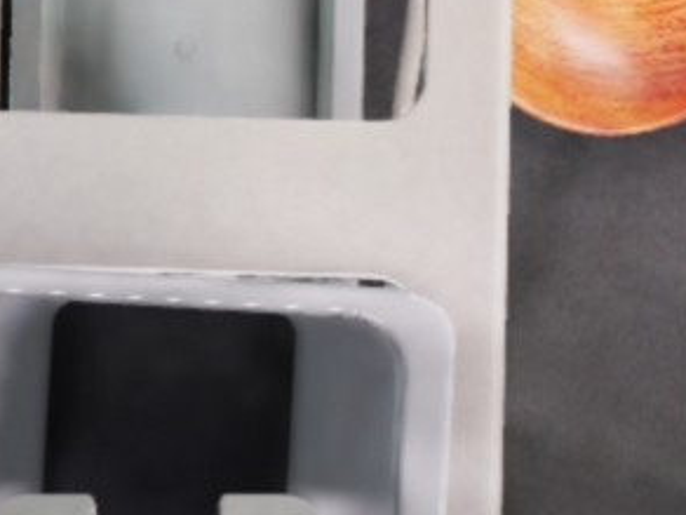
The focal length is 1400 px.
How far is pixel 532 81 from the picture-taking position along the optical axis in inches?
10.71

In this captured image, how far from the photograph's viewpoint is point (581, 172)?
0.940ft

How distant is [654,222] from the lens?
0.288 meters

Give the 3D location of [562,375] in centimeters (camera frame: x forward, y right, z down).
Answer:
(28.6, 4.4, 2.3)

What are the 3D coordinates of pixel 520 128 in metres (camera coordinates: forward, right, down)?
(0.286, 0.035, -0.026)

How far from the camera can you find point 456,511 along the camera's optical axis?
4.80 inches

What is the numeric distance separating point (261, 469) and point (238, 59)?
0.085m

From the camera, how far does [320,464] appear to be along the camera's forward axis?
0.602 ft

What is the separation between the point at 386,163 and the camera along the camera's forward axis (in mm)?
122

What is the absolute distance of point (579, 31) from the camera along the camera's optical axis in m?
0.284

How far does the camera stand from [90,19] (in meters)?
0.272

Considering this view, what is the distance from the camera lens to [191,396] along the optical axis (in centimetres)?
23.5

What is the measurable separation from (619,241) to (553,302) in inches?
0.71

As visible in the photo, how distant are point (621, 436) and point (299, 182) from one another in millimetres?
181

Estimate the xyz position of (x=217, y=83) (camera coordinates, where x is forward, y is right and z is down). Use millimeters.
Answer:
(275, -25, -34)
